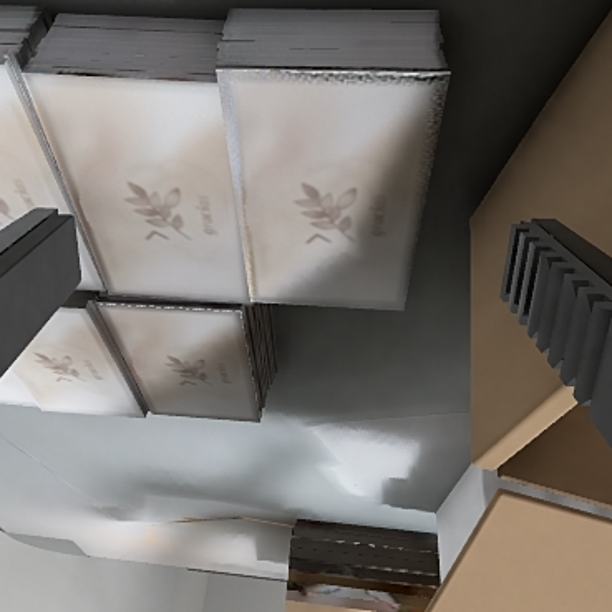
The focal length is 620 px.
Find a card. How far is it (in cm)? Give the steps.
Pixel: (317, 191)
Edges: (234, 186), (427, 191)
Size in the image = √((427 - 234)² + (191 - 186)²) = 193 px
Physical size ≈ 5.1 cm
Distance from the camera = focal length × physical size / size in the image = 620 × 5.1 / 193 = 16.4 cm
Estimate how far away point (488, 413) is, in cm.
14.8
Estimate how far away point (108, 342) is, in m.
0.238
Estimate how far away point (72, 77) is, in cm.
14.5
